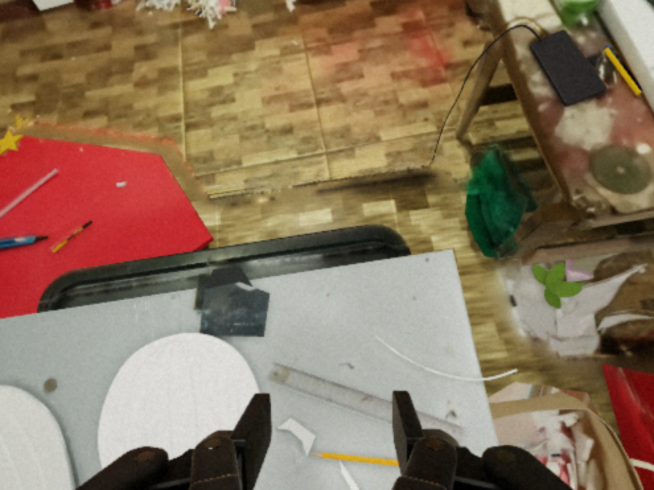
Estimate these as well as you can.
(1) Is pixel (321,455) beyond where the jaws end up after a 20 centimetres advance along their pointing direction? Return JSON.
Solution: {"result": true}
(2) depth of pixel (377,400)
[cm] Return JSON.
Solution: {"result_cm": 56.6}
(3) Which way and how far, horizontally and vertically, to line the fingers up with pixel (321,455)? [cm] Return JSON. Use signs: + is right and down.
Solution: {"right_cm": -3.2, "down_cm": 25.3}
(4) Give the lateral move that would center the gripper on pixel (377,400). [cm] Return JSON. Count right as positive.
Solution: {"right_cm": 5.2}
